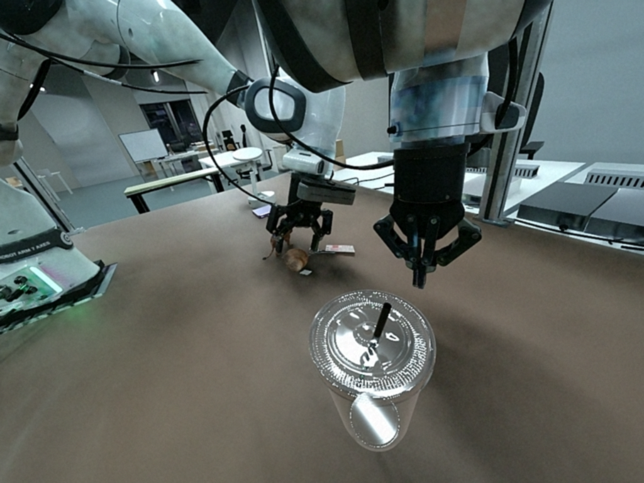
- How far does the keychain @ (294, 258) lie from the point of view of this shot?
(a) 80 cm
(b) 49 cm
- (b)
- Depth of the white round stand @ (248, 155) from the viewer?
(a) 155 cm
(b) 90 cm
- (b)
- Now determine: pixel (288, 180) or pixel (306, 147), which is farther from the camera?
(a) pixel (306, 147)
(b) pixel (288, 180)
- (b)
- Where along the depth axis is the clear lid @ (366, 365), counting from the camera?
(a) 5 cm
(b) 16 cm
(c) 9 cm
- (b)
